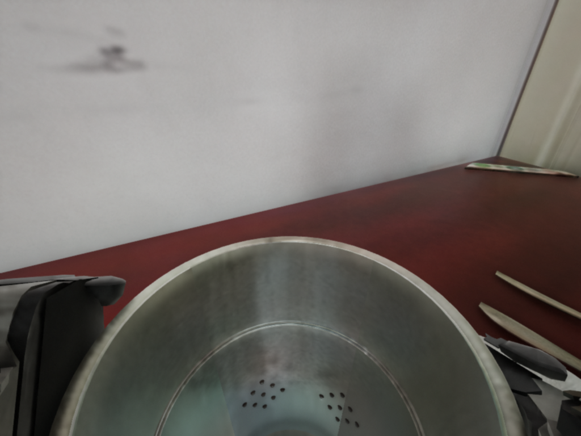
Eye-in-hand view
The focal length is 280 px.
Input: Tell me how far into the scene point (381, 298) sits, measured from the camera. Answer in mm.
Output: around 87mm
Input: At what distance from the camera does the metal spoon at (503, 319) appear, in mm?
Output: around 208mm
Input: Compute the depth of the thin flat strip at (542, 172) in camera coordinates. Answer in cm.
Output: around 48.1cm
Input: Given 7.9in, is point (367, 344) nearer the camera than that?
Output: yes
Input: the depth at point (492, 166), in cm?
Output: around 51.0cm
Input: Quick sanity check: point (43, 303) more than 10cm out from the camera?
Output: no
